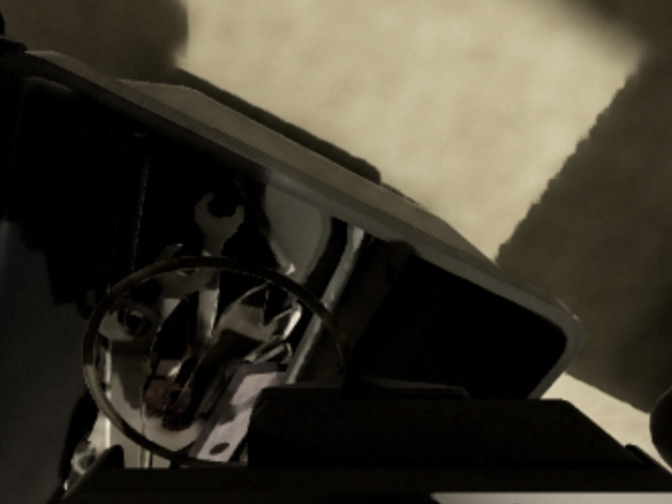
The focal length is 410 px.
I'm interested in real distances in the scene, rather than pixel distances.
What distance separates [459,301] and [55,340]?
0.183m

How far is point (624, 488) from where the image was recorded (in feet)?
0.204

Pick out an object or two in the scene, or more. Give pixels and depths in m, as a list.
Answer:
- thin ring [291,285]: 0.143 m
- spanner [216,240]: 0.208 m

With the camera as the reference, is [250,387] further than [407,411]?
Yes

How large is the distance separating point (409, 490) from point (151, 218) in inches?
7.71

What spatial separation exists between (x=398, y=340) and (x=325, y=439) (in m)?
0.148

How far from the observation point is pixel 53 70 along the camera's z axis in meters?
0.099

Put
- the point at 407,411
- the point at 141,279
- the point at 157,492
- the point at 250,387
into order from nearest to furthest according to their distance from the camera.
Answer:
the point at 157,492
the point at 407,411
the point at 141,279
the point at 250,387

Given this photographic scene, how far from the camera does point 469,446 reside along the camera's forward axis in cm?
7.5

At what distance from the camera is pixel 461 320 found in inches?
6.99

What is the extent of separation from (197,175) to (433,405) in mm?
167

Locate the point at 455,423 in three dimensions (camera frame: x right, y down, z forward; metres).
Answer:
(0.024, 0.035, 0.082)

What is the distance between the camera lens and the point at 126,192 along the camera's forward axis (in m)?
0.175

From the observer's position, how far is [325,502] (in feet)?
0.197

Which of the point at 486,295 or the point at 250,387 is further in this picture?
the point at 250,387

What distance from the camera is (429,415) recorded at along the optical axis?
8.3cm

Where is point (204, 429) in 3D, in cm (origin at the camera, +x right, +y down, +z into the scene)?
(-7.1, 9.5, 21.1)

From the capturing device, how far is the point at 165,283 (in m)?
0.203
